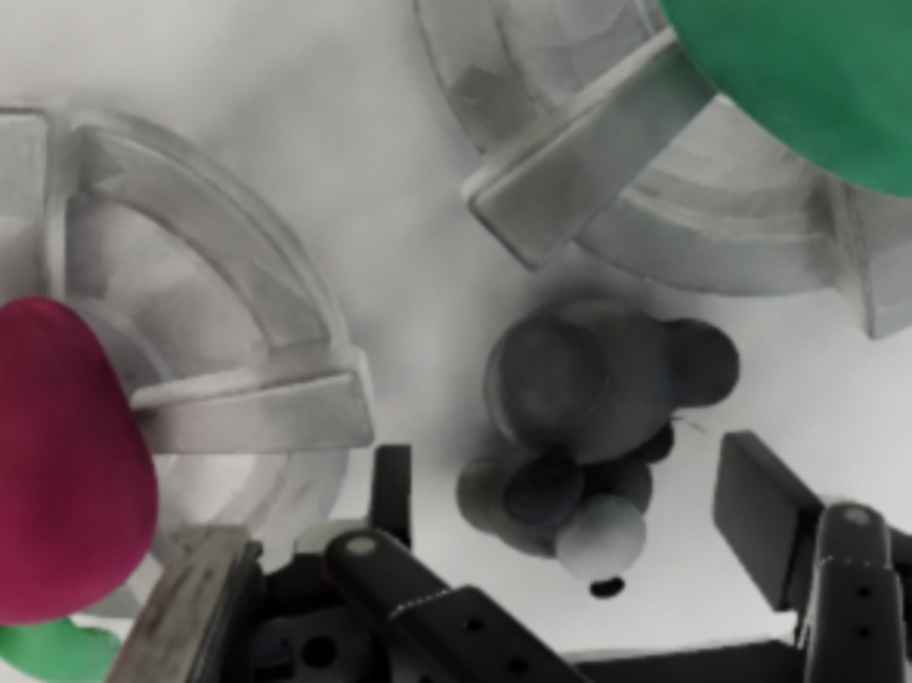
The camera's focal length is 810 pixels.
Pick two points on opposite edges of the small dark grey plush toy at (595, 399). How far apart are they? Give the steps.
Real size: about 5.5 cm
Edges: (513, 548), (644, 312)
Size in pixels = sqrt((644 - 513)^2 + (548 - 312)^2) = 270 px
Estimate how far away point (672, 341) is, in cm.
14.6
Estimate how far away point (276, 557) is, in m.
0.187
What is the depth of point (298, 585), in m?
0.118
